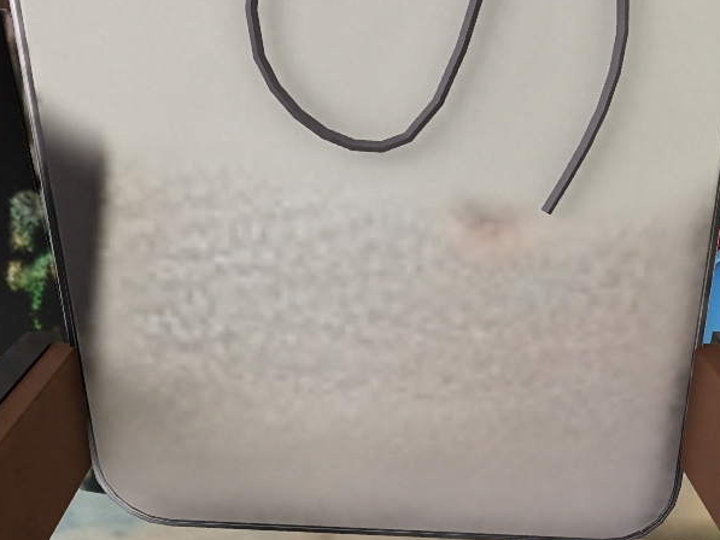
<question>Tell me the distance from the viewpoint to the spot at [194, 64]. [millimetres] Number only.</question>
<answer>72</answer>
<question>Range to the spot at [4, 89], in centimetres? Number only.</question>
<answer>12.8</answer>
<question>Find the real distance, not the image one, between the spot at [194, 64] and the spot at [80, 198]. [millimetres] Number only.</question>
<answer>19</answer>
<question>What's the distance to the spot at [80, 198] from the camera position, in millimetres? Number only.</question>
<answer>76</answer>
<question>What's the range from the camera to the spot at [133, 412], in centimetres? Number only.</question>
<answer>8.3</answer>
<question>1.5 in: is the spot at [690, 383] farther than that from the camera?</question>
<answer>Yes</answer>
